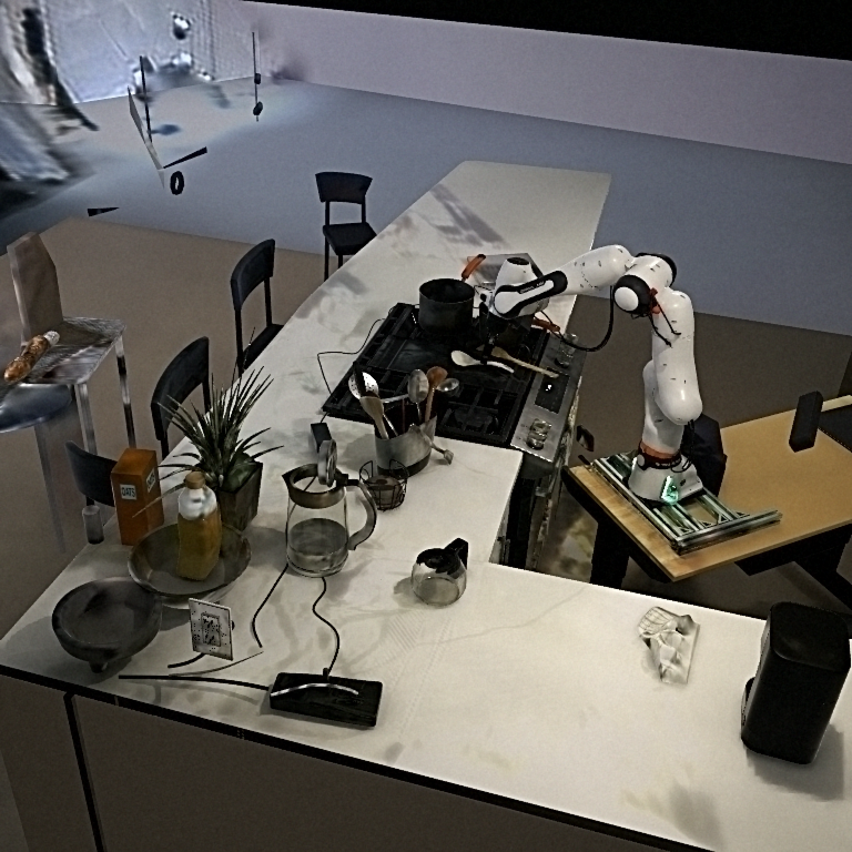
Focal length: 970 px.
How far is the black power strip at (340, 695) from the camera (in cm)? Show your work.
Actual span ≈ 21.8 cm
Edge pixels: (274, 683), (380, 703)
Apparent span = √((380 - 274)² + (703 - 683)²) = 108 px
Distance = focal length · actual span / apparent span = 970 · 21.8 / 108 = 195.8 cm
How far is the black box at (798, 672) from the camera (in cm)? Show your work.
Actual span ≈ 29.9 cm
Edge pixels: (772, 756), (819, 609)
Apparent span = √((819 - 772)² + (756 - 609)²) = 154 px
Distance = focal length · actual span / apparent span = 970 · 29.9 / 154 = 188.3 cm
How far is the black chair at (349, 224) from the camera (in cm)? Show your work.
Actual span ≈ 23.3 cm
Edge pixels: (322, 226), (368, 223)
Apparent span = √((368 - 322)² + (226 - 223)²) = 46 px
Distance = focal length · actual span / apparent span = 970 · 23.3 / 46 = 491.3 cm
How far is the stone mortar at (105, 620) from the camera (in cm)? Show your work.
Actual span ≈ 21.1 cm
Edge pixels: (61, 645), (155, 593)
Apparent span = √((155 - 61)² + (645 - 593)²) = 107 px
Distance = focal length · actual span / apparent span = 970 · 21.1 / 107 = 191.3 cm
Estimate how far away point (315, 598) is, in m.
2.196
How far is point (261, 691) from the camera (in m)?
1.958
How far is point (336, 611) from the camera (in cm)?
216.3
